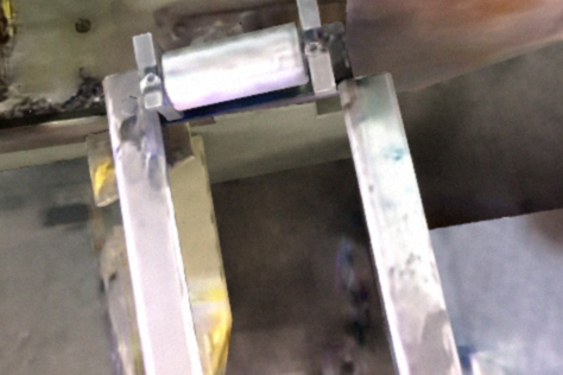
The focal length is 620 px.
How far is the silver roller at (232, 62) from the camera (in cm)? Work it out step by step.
True size: about 4.9 cm
Endpoints: (227, 38), (240, 97)
Apparent size = sqrt((240 - 227)^2 + (97 - 38)^2) = 60 px
Depth = focal length * true size / apparent size = 620 * 4.9 / 60 = 50.6 cm
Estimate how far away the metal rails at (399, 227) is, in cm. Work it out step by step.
True size: about 4.7 cm
Endpoints: (369, 235), (426, 221)
Apparent size = sqrt((426 - 369)^2 + (235 - 221)^2) = 59 px
Depth = focal length * true size / apparent size = 620 * 4.7 / 59 = 49.4 cm
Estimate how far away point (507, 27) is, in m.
0.608
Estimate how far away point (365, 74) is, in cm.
72.0
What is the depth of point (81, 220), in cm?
86.8
